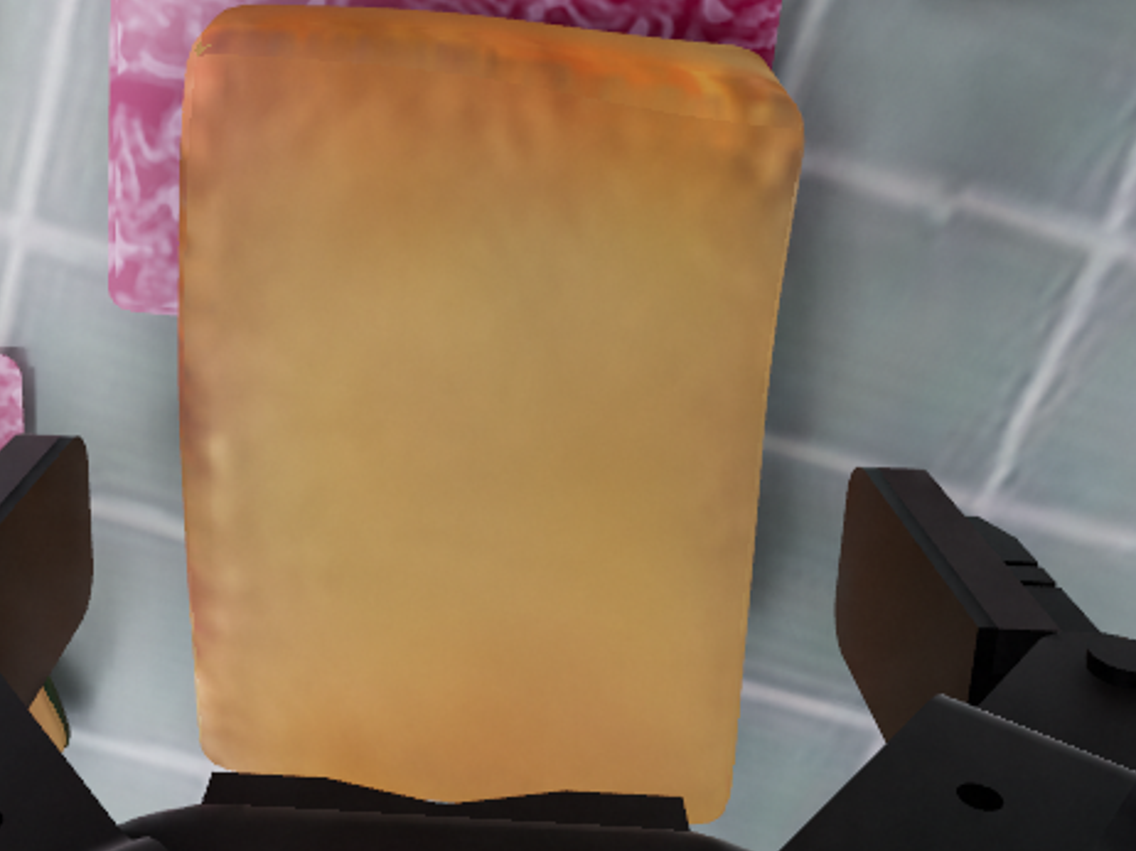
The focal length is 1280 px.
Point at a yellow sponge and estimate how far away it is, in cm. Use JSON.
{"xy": [520, 239], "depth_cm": 14.7}
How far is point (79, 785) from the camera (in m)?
0.073
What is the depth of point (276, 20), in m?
0.152
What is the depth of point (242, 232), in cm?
14.9
